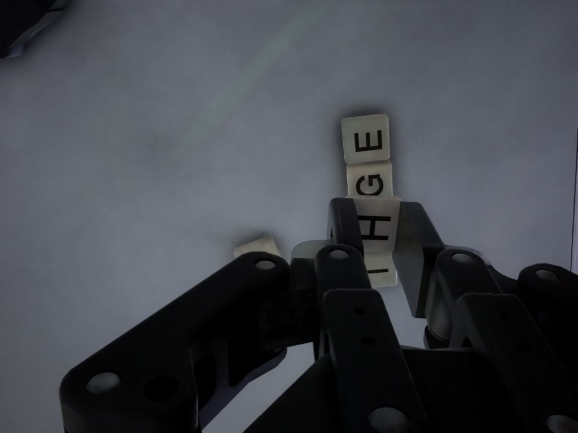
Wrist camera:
Question: I'd like the distance from the camera to the point at (x=125, y=84).
Answer: 208 millimeters

Question: Depth reading at the point at (x=190, y=79)?
Answer: 206 millimeters

Question: quick q: the point at (x=503, y=209) under 90 millimeters from the cam?
Answer: no

Question: How far back from the lens is the point at (x=564, y=216)?
Answer: 227 millimeters

Question: The point at (x=494, y=381) is how far from the camera?
Answer: 85 millimeters

Question: Give the depth of the point at (x=174, y=190) relative to the camera.
Answer: 226 millimeters

